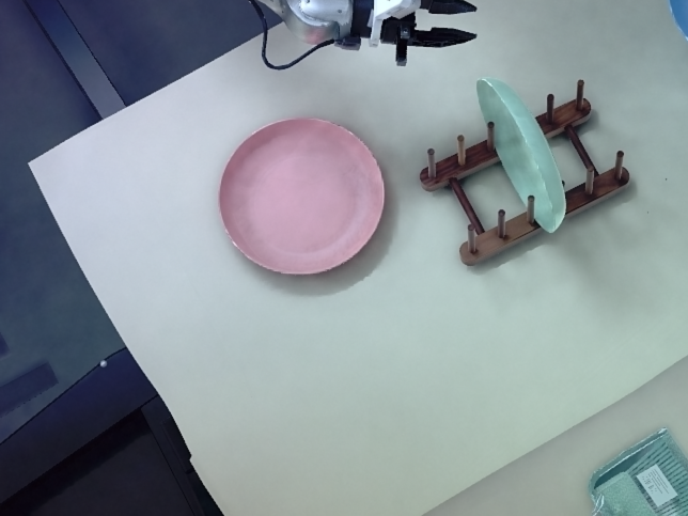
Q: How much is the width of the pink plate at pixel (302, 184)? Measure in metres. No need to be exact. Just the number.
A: 0.2
